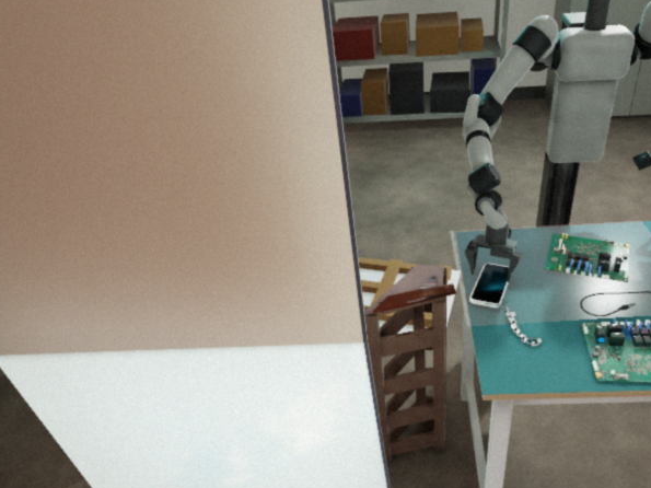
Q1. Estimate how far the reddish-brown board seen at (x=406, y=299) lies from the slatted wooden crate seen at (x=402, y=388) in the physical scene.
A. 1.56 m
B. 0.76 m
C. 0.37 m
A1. C

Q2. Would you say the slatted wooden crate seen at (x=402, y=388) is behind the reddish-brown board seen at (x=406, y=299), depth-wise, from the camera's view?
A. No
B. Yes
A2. B

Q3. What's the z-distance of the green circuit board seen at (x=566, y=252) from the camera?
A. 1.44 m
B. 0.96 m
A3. A

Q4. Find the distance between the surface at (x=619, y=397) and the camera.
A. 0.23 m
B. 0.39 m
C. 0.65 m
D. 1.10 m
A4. D

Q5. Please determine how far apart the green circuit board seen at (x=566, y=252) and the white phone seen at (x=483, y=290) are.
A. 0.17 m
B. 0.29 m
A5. B

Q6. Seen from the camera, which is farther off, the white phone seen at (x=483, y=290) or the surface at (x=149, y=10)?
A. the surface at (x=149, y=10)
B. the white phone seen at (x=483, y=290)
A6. B

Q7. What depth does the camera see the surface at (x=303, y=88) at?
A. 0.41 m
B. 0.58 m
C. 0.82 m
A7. C

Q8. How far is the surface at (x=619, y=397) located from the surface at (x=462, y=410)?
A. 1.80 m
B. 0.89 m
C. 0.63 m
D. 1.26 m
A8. B

